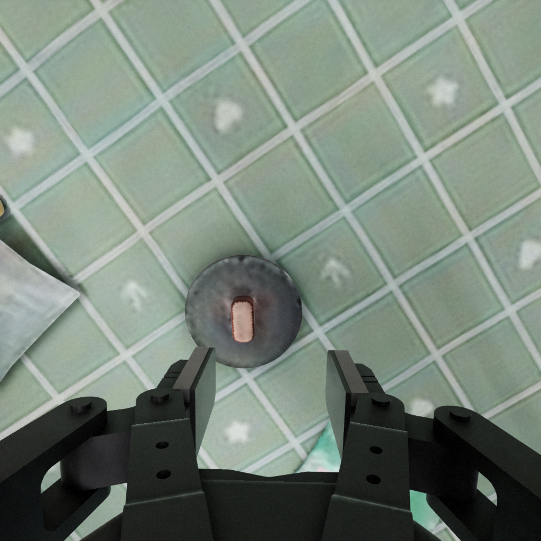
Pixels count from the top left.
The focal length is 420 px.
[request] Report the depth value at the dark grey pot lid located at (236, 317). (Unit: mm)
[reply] 206 mm
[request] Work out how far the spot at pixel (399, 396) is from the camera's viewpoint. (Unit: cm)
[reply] 24.7 cm
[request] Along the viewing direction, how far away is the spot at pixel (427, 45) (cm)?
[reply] 21.2 cm
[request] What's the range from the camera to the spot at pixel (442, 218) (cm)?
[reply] 22.8 cm
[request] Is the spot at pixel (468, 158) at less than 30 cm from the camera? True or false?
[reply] true
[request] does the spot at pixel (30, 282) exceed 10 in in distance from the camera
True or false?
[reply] false
